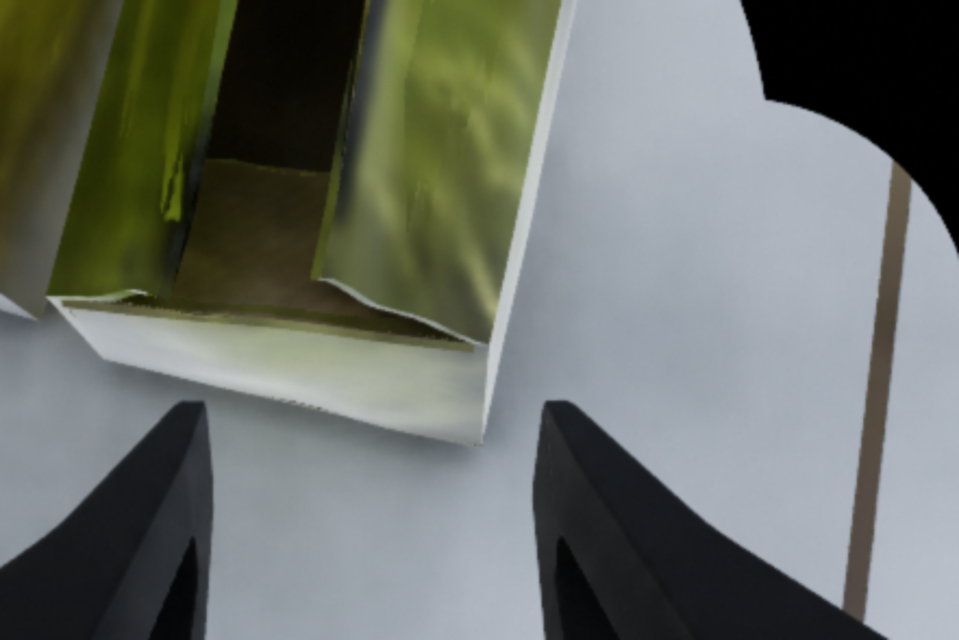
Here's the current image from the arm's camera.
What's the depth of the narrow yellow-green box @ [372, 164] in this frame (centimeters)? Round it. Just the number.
19
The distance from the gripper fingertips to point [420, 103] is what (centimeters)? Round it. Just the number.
8
